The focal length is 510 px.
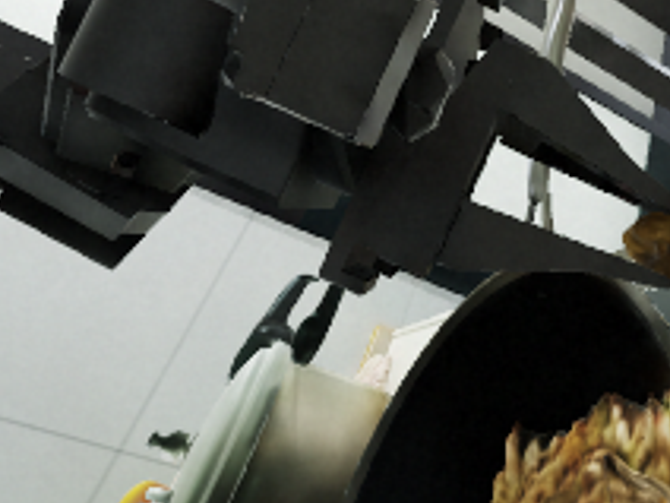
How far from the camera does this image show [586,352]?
28.0 cm

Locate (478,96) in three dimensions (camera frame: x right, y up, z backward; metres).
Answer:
(0.042, 0.044, -0.134)

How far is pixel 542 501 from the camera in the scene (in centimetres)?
30.0

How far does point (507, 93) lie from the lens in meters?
0.130

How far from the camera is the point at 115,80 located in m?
0.169

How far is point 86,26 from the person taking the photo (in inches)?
6.88

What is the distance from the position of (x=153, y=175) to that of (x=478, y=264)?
24.5 centimetres

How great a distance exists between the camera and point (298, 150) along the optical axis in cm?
15.4

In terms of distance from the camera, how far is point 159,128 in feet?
0.558

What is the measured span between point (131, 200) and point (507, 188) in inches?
49.27

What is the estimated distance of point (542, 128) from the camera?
5.13 inches

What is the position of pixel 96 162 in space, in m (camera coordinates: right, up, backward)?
(-0.120, 0.055, -0.338)

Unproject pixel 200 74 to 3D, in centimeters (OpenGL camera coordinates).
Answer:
(-3.6, 5.6, -17.0)

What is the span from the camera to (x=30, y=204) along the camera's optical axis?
0.435 m
